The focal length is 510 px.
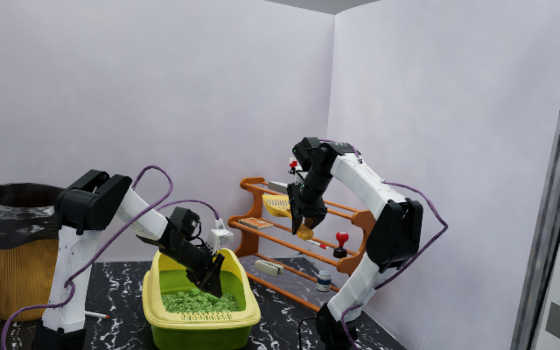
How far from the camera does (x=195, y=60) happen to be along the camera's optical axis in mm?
1699

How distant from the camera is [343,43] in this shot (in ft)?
5.725

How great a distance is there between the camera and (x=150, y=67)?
1652 millimetres

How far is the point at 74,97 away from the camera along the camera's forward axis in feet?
5.221

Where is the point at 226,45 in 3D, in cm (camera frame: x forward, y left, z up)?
(172.8, 18.2, 43.7)

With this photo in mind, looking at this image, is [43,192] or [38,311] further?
[43,192]

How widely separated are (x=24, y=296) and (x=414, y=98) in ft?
3.589

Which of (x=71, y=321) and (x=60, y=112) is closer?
(x=71, y=321)

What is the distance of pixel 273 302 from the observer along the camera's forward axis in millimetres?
1538

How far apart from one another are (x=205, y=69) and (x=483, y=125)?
3.111 ft

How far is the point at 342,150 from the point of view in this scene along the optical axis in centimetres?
113.2

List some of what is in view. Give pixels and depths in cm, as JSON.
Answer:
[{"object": "orange booklet", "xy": [262, 226], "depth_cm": 174.5}, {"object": "litter scoop", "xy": [284, 212], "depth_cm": 136.0}, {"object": "stapler", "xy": [273, 268], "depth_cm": 168.8}]

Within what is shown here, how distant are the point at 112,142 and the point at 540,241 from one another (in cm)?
126.7

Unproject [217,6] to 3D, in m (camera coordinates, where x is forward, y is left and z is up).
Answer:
(1.690, 0.207, 0.558)

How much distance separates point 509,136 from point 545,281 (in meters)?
0.305

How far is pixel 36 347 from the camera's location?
3.125ft

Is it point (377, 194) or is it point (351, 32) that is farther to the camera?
point (351, 32)

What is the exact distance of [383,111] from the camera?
1.466 m
